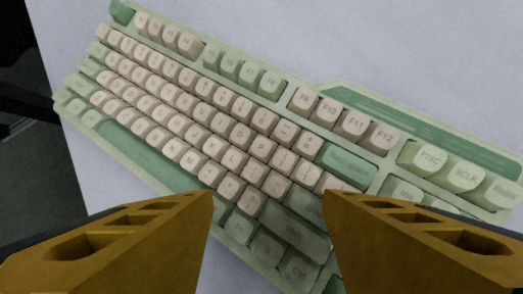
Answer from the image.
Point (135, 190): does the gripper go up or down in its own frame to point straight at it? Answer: Down.
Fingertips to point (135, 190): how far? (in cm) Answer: 14.7 cm.
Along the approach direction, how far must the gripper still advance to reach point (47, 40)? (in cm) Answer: 18.1 cm.
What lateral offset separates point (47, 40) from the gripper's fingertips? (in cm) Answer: Left by 30.2 cm.
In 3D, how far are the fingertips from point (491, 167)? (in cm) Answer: 13.9 cm.
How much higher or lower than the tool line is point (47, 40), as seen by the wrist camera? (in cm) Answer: Up by 12.2 cm.
